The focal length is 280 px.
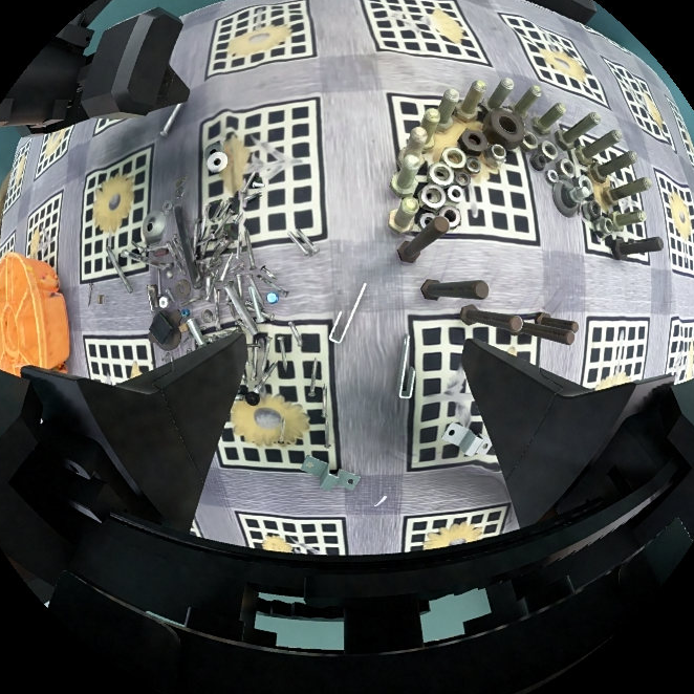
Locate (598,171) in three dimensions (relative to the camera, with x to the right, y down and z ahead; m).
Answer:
(0.237, -0.157, 0.151)

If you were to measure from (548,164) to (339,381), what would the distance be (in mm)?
261

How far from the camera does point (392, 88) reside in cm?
16.2

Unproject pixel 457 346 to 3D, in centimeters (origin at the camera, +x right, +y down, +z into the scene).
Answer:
(8.3, 0.0, 20.2)

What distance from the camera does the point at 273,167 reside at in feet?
0.599

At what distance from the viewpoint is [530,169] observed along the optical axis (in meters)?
0.167

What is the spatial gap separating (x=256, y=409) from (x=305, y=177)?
0.607 ft

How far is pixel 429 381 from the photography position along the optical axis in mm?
207

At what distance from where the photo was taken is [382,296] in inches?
7.76

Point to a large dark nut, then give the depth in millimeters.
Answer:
[500,121], 151 millimeters

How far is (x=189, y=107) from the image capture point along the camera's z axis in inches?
6.62

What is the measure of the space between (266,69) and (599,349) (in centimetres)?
40.8

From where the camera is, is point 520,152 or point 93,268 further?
point 93,268

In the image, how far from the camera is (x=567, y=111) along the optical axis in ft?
0.484

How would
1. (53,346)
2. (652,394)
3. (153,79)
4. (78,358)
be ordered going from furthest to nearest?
1. (78,358)
2. (53,346)
3. (153,79)
4. (652,394)

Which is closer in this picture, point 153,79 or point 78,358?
point 153,79

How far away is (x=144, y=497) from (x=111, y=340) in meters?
0.254

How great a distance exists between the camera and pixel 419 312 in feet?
0.651
